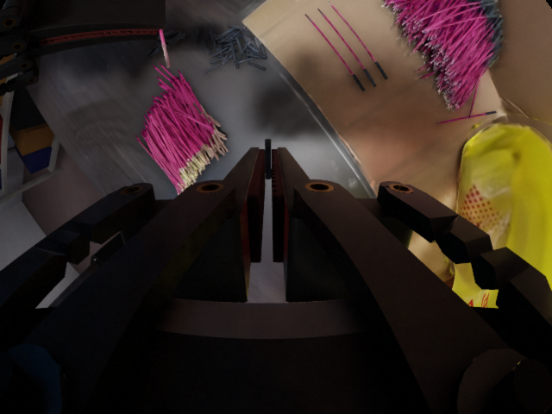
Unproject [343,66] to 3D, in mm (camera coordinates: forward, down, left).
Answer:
(191, -135, -65)

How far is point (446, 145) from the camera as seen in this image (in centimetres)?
20.5

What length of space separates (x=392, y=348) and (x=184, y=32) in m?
0.292

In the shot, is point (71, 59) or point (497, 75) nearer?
point (497, 75)

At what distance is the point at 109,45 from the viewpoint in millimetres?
200

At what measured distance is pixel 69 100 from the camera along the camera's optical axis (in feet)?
0.774

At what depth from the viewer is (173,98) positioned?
0.216m

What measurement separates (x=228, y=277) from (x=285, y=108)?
206mm

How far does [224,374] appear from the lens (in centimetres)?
1.7

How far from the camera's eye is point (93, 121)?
0.247 metres

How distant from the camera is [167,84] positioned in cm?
22.1

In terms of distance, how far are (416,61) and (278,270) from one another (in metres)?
0.299

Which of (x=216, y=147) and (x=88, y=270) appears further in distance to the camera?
(x=88, y=270)

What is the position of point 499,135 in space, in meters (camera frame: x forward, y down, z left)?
(0.166, -0.079, -0.247)

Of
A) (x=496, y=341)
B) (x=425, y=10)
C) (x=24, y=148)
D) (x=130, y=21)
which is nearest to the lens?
(x=496, y=341)

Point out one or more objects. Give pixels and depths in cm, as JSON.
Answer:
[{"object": "loose dark gray sleeves", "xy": [249, 40], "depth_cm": 19.0}]

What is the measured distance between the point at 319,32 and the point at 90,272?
49.7cm

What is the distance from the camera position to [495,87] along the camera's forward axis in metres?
0.162
